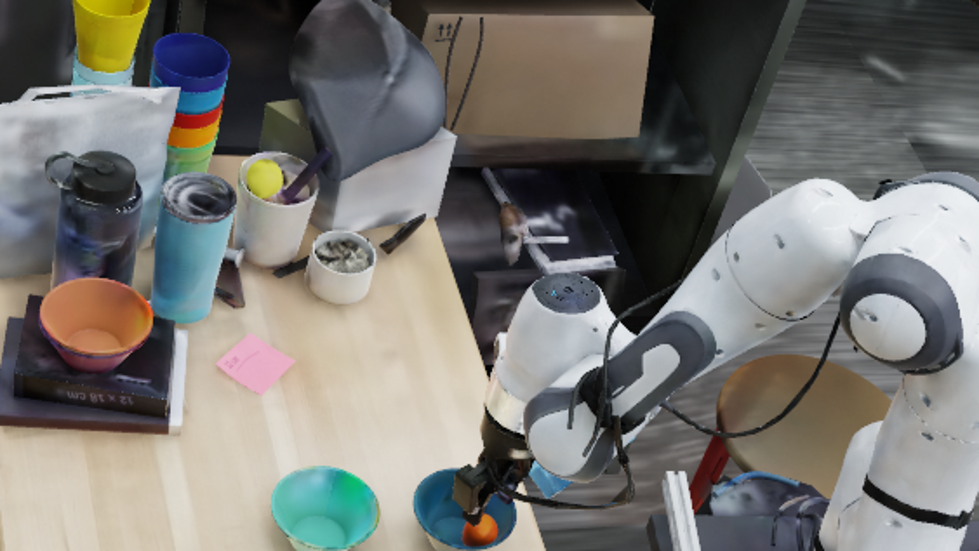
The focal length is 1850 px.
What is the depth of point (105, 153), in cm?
212.5
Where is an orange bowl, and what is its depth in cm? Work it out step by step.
Location: (93, 331)
Edge pixels: (39, 317), (153, 317)
Size in pixels = 153 - 39 = 114 px
Real size ~ 12.0 cm
Depth = focal length * real size / size in pixels = 1850 * 12.0 / 114 = 194.7 cm
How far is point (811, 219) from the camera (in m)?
1.640
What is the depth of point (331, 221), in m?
2.434
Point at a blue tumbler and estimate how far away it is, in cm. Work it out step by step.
Location: (192, 249)
Edge pixels: (155, 239), (224, 255)
Size in pixels = sqrt((224 - 155)**2 + (255 - 239)**2) = 71 px
Real size ~ 8.1 cm
Depth = focal length * real size / size in pixels = 1850 * 8.1 / 71 = 211.1 cm
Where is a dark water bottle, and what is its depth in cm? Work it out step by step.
Location: (105, 223)
Edge pixels: (57, 221), (140, 217)
Size in pixels = sqrt((140 - 57)**2 + (221 - 217)**2) = 83 px
Real size ~ 9.2 cm
Depth = focal length * real size / size in pixels = 1850 * 9.2 / 83 = 205.1 cm
